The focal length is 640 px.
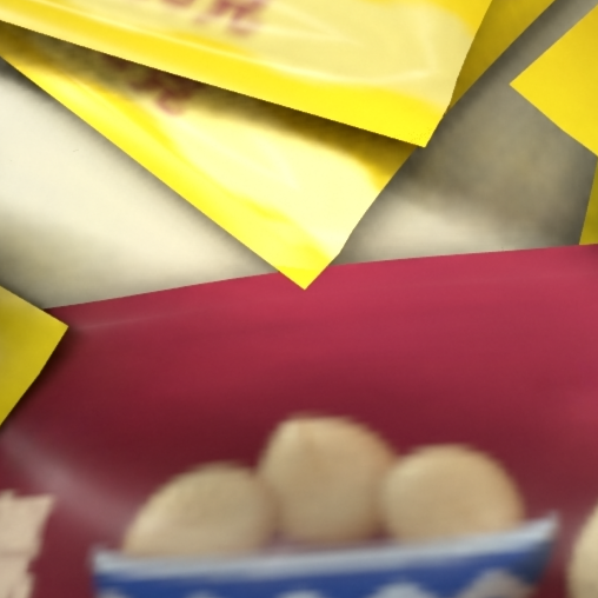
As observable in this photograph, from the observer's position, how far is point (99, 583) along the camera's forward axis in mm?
86

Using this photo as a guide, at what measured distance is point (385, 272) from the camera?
98 millimetres

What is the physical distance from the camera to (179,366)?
3.77 inches

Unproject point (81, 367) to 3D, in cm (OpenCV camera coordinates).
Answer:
(-3.3, 1.1, 9.8)

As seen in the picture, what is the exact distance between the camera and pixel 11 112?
0.108m

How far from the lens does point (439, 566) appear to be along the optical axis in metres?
0.086

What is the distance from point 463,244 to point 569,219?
0.059 ft

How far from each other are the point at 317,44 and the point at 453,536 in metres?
0.067

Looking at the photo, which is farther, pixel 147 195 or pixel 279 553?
pixel 147 195

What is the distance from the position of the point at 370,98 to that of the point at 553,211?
42mm

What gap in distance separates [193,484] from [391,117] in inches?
2.21

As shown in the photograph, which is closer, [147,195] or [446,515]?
[446,515]

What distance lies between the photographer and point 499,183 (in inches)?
4.27

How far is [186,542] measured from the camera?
0.283ft

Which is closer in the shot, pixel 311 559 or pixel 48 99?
pixel 311 559

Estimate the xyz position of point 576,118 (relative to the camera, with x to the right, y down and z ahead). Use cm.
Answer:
(3.1, -2.0, 7.2)

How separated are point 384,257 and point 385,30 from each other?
37 mm

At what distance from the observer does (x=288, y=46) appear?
84mm

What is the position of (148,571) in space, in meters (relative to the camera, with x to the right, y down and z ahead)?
(-0.020, 0.036, 0.086)

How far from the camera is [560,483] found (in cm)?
8.8
